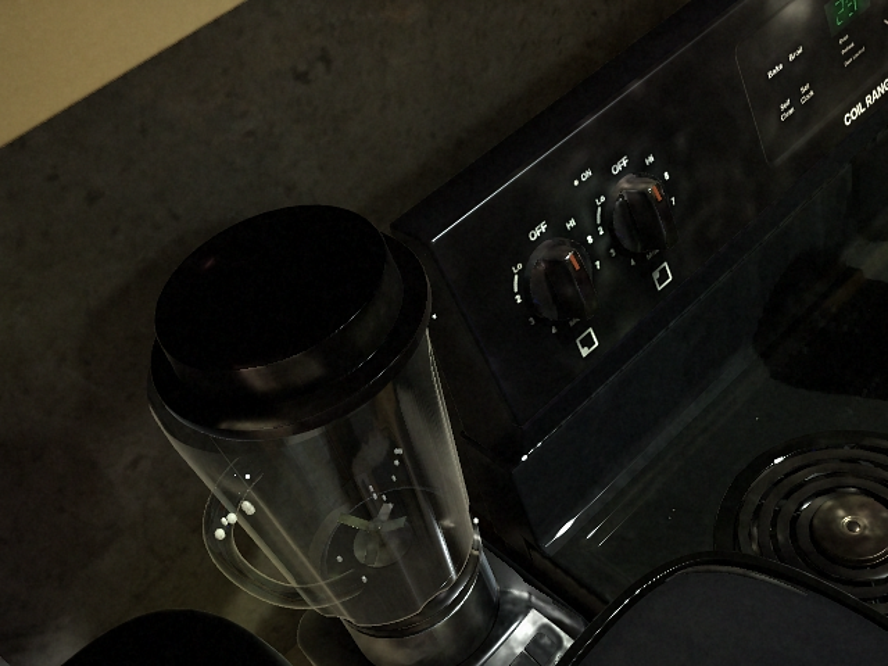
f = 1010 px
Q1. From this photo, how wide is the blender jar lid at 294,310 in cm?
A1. About 14.6 cm

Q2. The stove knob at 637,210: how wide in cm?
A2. About 4.0 cm

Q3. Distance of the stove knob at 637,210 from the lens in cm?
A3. About 62.0 cm

